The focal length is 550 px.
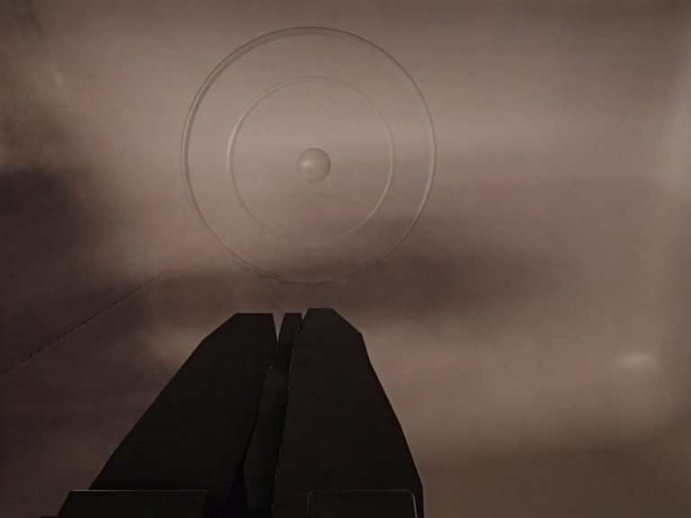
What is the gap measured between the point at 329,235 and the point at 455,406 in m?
0.06

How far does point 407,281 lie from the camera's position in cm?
14.4

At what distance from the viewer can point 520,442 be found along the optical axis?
152 millimetres

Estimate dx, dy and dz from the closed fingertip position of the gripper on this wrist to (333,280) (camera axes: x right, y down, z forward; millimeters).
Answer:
(7, -11, 50)

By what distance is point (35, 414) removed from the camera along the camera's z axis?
0.14 meters

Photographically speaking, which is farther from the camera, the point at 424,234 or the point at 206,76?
the point at 424,234

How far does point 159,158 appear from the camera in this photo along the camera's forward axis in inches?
4.83

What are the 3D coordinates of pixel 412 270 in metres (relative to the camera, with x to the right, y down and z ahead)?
(0.017, 0.003, 0.143)

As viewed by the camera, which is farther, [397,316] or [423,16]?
[397,316]

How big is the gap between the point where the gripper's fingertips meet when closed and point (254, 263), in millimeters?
49

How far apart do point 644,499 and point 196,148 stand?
138mm

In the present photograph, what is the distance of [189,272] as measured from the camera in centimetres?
13.3

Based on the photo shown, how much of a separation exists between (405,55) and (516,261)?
61 millimetres

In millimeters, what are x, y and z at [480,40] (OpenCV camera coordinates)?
(31, -50, 126)

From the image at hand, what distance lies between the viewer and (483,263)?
14.7 centimetres

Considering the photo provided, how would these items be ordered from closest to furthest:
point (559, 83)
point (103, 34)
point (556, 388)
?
point (103, 34), point (559, 83), point (556, 388)

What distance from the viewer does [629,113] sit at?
13.9 centimetres

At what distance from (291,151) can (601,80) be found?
3.06 inches

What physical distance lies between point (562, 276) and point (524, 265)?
0.042ft

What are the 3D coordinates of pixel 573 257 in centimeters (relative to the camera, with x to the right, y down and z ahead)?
(6.2, 0.0, 15.1)

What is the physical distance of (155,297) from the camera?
133mm

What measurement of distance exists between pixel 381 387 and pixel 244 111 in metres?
0.08

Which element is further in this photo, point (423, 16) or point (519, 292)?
point (519, 292)

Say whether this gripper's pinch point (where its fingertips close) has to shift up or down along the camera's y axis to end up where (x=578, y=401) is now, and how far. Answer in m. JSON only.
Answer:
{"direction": "down", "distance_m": 0.025}

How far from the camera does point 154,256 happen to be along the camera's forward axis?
0.13m

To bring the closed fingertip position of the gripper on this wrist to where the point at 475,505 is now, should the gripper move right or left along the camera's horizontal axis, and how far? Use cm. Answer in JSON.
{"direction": "right", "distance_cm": 4.1}

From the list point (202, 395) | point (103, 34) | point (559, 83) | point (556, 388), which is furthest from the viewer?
point (556, 388)
